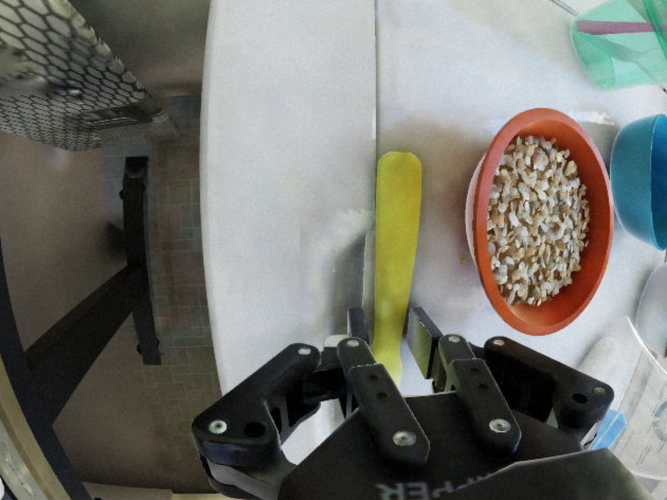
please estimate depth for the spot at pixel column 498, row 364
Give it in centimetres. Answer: 11.2
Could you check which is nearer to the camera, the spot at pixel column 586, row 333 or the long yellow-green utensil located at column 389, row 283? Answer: long yellow-green utensil located at column 389, row 283
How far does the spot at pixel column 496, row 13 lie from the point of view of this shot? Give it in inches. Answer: 5.7
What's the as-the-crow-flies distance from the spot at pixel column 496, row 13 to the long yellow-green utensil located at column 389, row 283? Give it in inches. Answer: 7.0
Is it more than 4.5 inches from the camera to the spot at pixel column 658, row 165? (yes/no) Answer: yes
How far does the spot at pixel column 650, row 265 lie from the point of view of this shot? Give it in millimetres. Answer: 245
